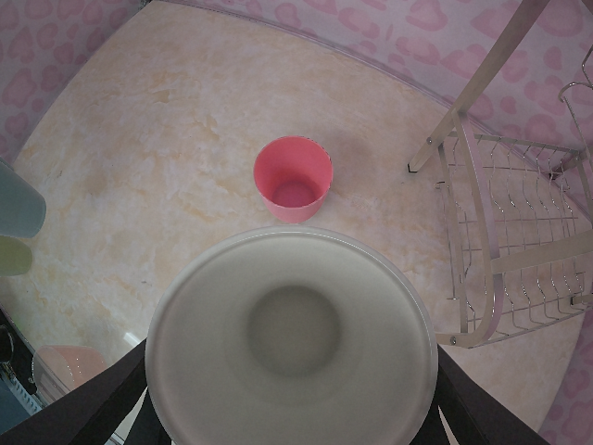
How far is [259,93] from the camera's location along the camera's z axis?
16.77 inches

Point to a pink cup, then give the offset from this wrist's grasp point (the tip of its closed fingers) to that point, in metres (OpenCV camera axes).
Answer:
(294, 162), offset (-0.001, -0.114, 0.251)

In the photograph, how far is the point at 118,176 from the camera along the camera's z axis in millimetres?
394

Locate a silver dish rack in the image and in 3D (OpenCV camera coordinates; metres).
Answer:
(523, 18), at (0.159, -0.143, 0.129)

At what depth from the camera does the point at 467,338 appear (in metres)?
0.235

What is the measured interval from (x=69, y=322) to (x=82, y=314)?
32 mm

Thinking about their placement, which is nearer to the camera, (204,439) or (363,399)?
(204,439)

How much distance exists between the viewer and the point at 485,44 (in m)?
0.310

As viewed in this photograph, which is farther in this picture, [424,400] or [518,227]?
[518,227]

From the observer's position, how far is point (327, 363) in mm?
155

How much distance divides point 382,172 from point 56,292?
52.6cm

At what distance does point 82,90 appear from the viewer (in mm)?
440

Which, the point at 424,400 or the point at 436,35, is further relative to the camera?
the point at 436,35

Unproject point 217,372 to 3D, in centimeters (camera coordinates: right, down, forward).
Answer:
(-3.4, 6.5, 11.5)

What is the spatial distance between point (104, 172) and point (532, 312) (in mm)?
705

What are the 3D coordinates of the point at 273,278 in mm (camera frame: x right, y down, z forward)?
(-12, 29, 150)

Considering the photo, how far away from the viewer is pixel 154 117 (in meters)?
0.418

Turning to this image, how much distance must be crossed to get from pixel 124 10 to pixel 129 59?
243mm

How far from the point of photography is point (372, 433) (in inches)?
3.13
